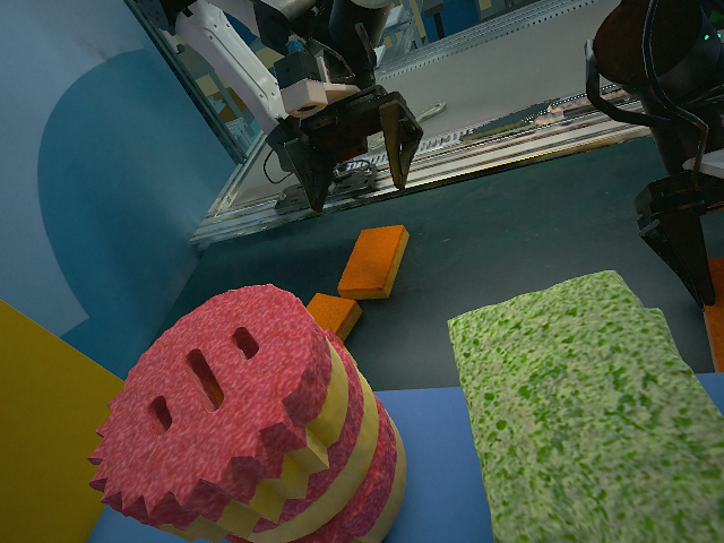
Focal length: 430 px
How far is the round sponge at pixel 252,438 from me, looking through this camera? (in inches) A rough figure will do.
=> 6 inches
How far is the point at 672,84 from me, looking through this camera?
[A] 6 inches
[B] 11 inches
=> [B]
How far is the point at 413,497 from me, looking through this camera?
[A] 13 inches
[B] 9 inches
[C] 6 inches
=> [B]
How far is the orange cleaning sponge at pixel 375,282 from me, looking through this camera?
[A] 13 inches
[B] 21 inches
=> [B]
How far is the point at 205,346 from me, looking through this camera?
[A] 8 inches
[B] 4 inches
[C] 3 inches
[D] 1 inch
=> [A]
